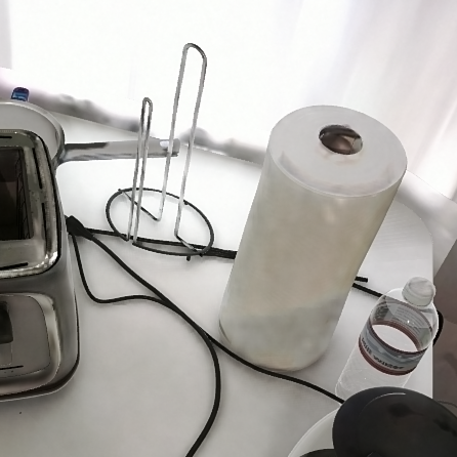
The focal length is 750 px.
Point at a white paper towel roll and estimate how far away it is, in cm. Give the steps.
Location: (345, 168)
Opposite edges: (249, 212), (362, 263)
Size in the image = √((362 - 249)² + (263 - 212)²) = 124 px
Physical size ≈ 12.2 cm
Distance from the camera = focal length · physical size / size in the image = 750 · 12.2 / 124 = 73.8 cm
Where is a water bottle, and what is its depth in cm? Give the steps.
Location: (375, 359)
Opposite edges: (359, 336), (416, 364)
Size in the image = √((416 - 359)² + (364 - 336)²) = 64 px
Physical size ≈ 6.1 cm
Distance from the camera = focal length · physical size / size in the image = 750 · 6.1 / 64 = 71.5 cm
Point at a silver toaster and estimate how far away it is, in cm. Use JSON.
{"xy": [7, 328], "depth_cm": 68.9}
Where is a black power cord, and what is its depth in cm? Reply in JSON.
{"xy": [73, 221], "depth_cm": 96.0}
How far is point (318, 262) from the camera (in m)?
0.715
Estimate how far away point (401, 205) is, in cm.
108.0
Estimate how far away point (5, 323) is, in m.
0.692
